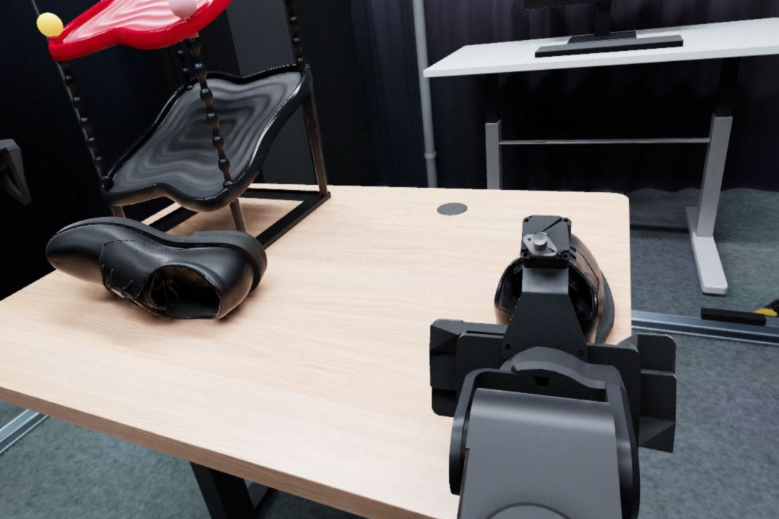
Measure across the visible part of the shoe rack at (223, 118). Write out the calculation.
True size ≈ 35.0 cm
Opposite edges: (80, 125), (307, 70)
Size in pixels = √((307 − 80)² + (125 − 70)²) = 234 px
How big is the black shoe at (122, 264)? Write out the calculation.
True size ≈ 27.2 cm
Opposite edges: (46, 256), (259, 281)
Size in pixels = √((259 − 46)² + (281 − 256)²) = 214 px
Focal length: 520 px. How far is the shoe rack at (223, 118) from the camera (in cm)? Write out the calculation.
Depth = focal length × true size / size in pixels = 520 × 35.0 / 234 = 77.8 cm
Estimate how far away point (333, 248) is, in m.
0.749
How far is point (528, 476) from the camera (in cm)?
20.2
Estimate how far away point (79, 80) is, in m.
1.878
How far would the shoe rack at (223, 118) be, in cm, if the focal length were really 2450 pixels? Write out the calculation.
Depth = focal length × true size / size in pixels = 2450 × 35.0 / 234 = 366.5 cm
